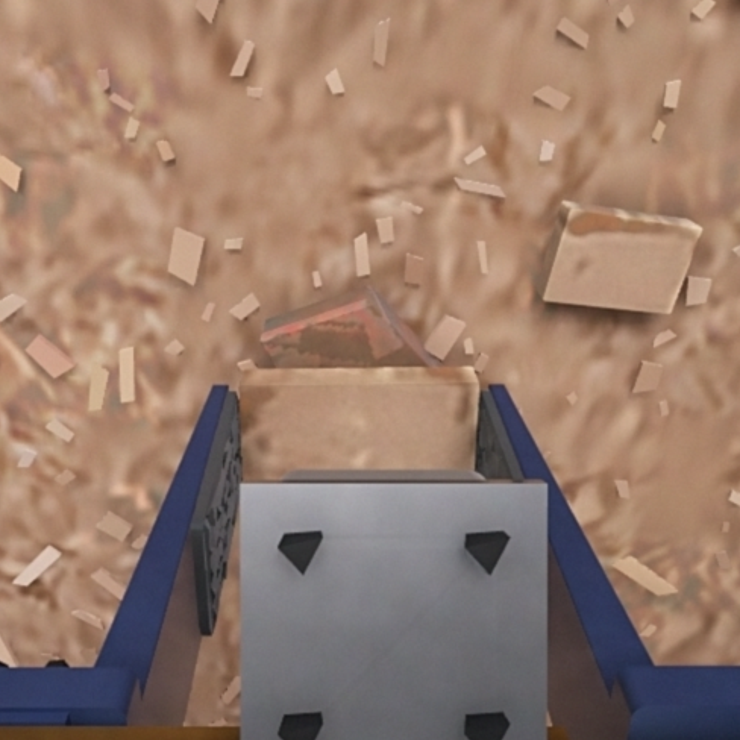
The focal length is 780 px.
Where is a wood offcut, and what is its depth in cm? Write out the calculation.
Position in the image: (592, 258)
Endpoints: (547, 249), (686, 270)
Apparent span = sqrt((686 - 547)^2 + (270 - 249)^2) = 141 px
True span ≈ 3.4 cm
Depth = focal length * true span / apparent span = 780 * 3.4 / 141 = 18.8 cm
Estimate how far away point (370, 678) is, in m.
0.068
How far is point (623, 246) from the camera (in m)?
0.188
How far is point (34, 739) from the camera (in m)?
0.088
